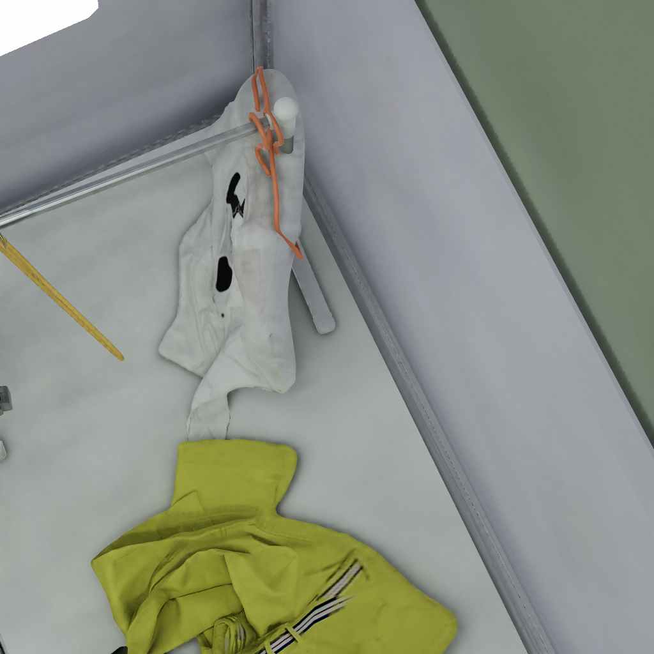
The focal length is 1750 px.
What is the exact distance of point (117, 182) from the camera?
7.474 ft

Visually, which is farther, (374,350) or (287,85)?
(374,350)

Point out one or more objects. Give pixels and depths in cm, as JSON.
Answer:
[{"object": "orange hanger", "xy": [267, 142], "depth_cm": 230.1}, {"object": "clothes rack", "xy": [211, 143], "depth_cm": 229.1}, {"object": "yellow hanger", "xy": [23, 267], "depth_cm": 245.8}]

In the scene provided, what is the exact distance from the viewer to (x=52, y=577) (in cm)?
262.9

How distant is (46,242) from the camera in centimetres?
275.3

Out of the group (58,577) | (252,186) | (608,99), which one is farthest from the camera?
(58,577)

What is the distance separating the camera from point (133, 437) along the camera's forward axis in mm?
2683

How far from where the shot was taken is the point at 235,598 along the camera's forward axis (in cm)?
260.4

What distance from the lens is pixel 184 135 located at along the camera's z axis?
2861mm

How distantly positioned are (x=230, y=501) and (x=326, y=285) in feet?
1.223

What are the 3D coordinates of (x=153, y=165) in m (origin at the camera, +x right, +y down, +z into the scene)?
(-0.225, -0.210, 2.282)

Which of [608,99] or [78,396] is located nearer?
[608,99]

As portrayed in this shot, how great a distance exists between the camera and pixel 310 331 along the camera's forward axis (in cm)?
273.0

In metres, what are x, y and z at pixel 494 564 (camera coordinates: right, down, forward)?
(0.255, 0.362, 2.668)

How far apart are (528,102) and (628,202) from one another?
19.2cm

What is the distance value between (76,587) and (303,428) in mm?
417

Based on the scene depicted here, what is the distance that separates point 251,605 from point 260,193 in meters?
0.613

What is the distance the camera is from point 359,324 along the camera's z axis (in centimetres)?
273.5
